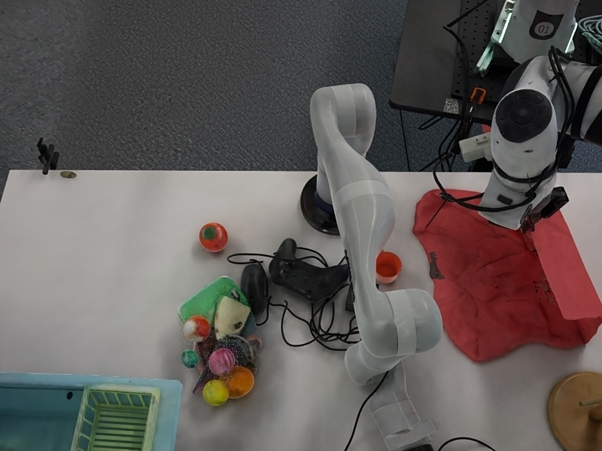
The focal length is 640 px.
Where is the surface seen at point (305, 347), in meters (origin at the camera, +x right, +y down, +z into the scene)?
(0.010, 0.236, 1.243)

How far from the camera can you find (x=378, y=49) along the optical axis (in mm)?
2640

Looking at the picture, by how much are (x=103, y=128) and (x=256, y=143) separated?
59.1 cm

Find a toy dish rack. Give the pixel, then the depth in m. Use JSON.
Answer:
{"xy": [154, 393], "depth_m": 1.094}

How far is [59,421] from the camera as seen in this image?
46.01 inches

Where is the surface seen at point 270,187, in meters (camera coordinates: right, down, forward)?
(-0.067, -0.084, 1.428)

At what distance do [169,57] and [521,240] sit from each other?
1781 mm

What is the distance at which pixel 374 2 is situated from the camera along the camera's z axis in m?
2.78

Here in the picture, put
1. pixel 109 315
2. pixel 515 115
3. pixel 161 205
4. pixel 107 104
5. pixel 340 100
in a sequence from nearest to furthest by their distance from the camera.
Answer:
pixel 515 115 < pixel 340 100 < pixel 109 315 < pixel 161 205 < pixel 107 104

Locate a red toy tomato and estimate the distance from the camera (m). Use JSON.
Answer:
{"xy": [216, 242], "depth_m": 1.314}

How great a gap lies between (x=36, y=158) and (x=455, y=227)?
1675mm

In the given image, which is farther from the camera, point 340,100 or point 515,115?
point 340,100

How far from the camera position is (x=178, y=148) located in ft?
7.87

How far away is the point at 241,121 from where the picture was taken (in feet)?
8.07

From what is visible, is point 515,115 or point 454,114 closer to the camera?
point 515,115

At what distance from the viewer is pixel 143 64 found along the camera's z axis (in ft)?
8.57

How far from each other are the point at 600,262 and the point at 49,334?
3.685 feet

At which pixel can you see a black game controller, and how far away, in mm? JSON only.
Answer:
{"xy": [285, 272], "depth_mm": 1271}

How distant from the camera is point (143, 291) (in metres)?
1.31

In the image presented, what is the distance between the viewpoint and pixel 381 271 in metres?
1.32
